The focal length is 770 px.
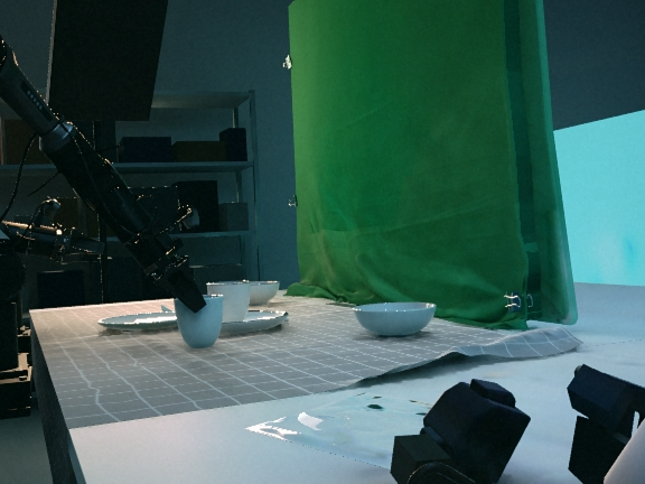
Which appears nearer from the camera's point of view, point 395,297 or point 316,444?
point 316,444

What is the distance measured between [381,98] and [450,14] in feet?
0.96

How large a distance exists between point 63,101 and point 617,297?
151.6cm

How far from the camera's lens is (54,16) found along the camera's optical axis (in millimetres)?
1999

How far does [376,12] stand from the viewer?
1.55 metres

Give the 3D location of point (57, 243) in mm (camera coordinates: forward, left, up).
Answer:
(1513, 517, -3)

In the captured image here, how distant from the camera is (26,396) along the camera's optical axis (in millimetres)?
957

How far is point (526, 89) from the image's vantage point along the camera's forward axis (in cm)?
116.4

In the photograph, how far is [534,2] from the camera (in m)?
1.14

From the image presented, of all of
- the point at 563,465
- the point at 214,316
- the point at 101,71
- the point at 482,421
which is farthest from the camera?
the point at 101,71

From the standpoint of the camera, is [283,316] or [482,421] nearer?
[482,421]

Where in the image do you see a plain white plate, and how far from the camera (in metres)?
(162, 323), 1.372 metres

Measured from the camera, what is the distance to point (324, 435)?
60.7 cm

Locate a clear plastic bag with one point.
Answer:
(368, 433)

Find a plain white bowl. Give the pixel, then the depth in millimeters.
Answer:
(409, 320), 1116 millimeters

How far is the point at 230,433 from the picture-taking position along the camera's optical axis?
641 mm

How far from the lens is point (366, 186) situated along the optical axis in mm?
1637

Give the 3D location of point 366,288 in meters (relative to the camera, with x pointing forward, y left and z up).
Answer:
(1.657, -0.096, -0.100)

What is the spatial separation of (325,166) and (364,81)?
0.923 feet

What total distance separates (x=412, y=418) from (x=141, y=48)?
5.742 ft
